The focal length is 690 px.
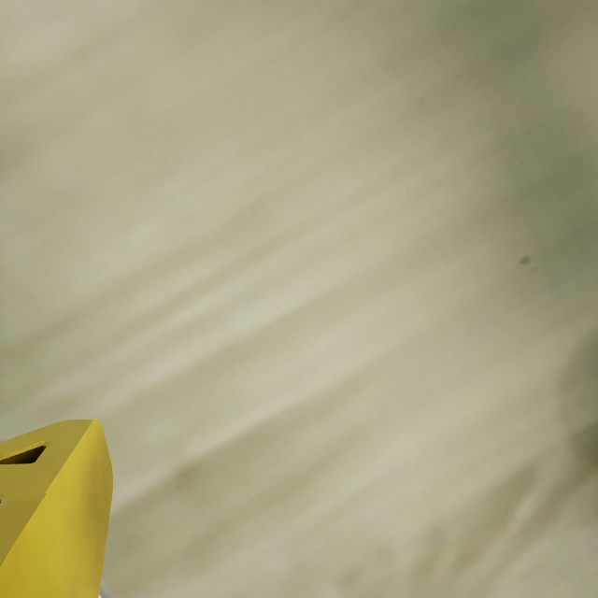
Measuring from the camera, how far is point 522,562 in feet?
1.16

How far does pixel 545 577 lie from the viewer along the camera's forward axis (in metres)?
0.35

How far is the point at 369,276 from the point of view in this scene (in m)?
0.33

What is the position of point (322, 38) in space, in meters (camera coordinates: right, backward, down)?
(0.011, -0.318, -0.121)

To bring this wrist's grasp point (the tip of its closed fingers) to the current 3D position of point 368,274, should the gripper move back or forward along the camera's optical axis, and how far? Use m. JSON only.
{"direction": "forward", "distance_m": 0.234}

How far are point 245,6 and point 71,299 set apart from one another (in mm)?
160

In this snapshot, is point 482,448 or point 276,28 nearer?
point 276,28

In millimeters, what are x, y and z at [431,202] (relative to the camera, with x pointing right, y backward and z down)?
(63, -329, -46)

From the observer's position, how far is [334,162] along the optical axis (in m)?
0.33

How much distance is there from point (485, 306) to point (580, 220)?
0.201ft

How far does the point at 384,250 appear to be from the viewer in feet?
1.09

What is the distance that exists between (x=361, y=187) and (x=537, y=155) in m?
0.09

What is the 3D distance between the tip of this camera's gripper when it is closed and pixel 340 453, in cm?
25.1

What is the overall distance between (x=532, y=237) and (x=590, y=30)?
9.9cm

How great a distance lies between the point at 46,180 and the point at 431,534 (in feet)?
0.84

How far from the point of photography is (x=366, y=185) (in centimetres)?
32.7

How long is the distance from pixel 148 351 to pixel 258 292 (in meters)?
0.06

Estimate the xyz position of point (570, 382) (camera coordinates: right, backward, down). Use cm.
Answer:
(13.5, -34.1, 4.2)

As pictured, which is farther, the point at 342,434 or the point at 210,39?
the point at 342,434

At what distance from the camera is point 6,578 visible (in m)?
0.06

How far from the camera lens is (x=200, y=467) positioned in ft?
1.12

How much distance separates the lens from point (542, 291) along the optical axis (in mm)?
335

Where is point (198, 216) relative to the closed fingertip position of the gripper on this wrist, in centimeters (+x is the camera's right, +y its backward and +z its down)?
(-5.8, -22.9, -5.9)

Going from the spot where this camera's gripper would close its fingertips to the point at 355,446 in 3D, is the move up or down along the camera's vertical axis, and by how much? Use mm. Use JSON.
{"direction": "down", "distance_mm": 54}

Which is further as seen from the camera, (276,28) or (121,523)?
(121,523)
